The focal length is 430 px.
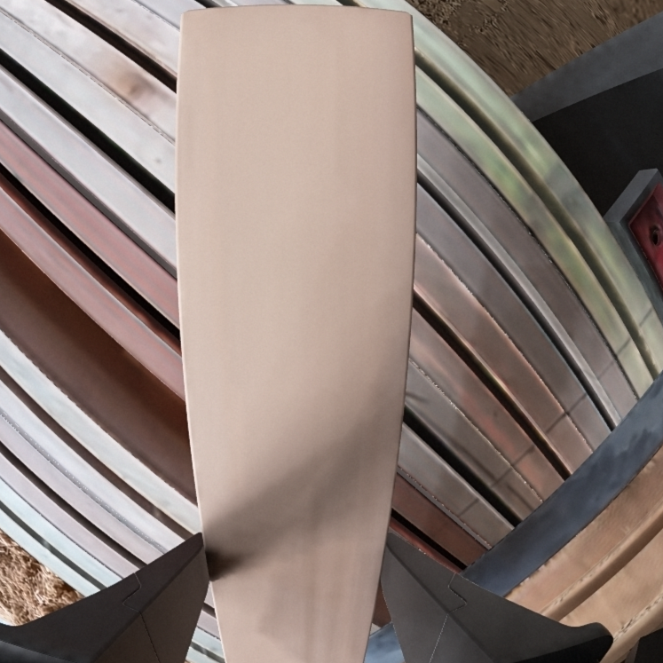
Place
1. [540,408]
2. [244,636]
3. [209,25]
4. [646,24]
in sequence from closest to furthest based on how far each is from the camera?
[209,25]
[244,636]
[540,408]
[646,24]

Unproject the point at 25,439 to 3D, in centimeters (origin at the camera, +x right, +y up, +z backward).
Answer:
(-14.6, -5.0, -16.3)

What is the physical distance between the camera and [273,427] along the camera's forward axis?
0.10 m

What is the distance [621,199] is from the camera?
16.5cm

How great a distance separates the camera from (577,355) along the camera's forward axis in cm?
18.2

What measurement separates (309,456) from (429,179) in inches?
4.85

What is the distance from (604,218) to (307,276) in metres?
0.16

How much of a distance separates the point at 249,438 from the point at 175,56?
5.74 inches

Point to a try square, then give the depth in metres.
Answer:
(645, 209), 0.161 metres

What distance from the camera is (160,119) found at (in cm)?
14.2

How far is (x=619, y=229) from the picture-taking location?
0.16 m

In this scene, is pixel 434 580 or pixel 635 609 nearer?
pixel 434 580

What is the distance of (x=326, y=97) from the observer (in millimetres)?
84

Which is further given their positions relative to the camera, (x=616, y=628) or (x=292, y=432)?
(x=616, y=628)

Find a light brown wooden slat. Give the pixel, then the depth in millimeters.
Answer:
(326,364), 98 millimeters

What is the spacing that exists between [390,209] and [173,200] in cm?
10.8

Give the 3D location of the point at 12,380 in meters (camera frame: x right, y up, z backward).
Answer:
(-0.152, -0.021, -0.164)

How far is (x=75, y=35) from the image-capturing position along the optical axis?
0.13 meters

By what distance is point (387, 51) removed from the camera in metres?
0.08
